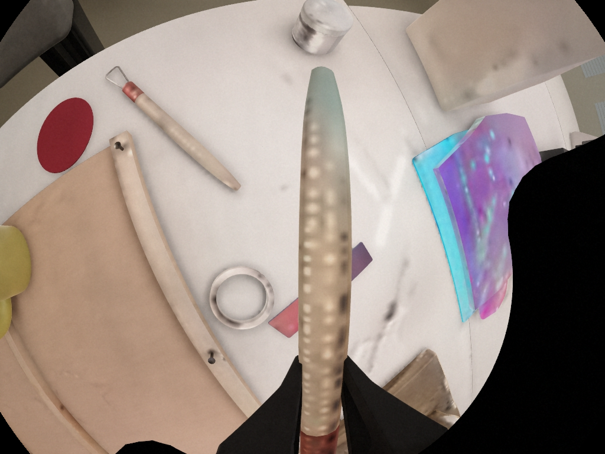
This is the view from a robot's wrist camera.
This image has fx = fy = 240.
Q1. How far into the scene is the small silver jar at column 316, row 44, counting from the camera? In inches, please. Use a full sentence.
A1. The small silver jar at column 316, row 44 lies at roughly 8.9 in from the camera.

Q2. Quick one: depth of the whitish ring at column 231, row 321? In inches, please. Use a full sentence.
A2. The distance from the camera to the whitish ring at column 231, row 321 is 8.6 in.

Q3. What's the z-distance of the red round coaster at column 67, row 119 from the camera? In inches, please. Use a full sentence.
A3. The red round coaster at column 67, row 119 sits 6.4 in from the camera.

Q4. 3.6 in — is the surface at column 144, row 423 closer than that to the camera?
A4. No

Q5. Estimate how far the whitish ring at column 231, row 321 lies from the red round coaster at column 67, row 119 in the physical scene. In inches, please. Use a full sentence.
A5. In the real scene, the red round coaster at column 67, row 119 and the whitish ring at column 231, row 321 are separated by 11.5 in, point to point.

